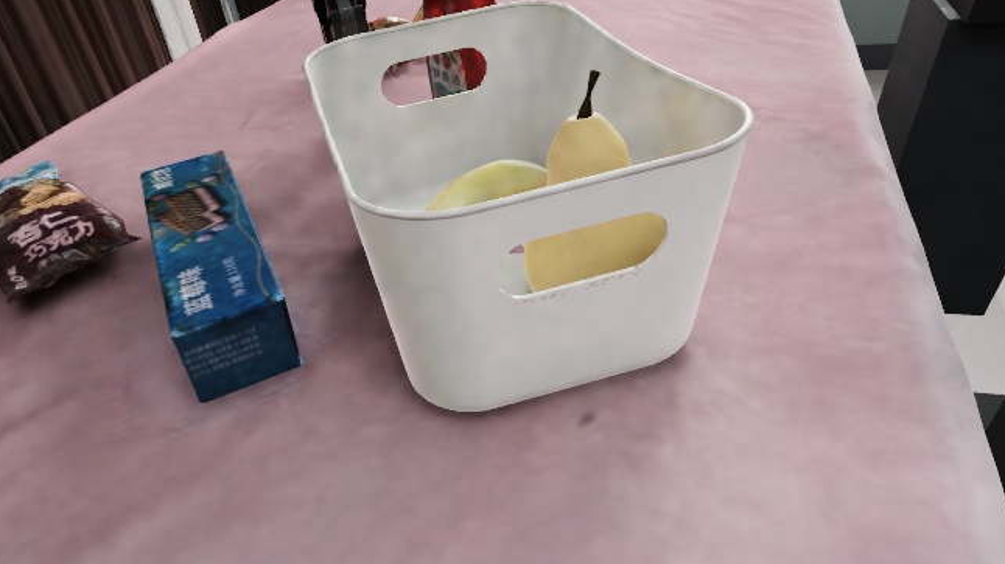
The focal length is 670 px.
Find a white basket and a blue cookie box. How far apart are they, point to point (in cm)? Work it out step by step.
White basket: at (450, 323), depth ≈ 26.7 cm
Blue cookie box: at (231, 328), depth ≈ 32.4 cm
Gap across the image ≈ 10.5 cm
Depth gap = 32.4 - 26.7 = 5.7 cm
Straight-line distance = √(gap across the image² + depth gap²) = √(10.5² + 5.7²) = 11.9 cm
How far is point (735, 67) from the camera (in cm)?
58.4
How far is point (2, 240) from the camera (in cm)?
46.7
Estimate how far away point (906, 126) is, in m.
0.689
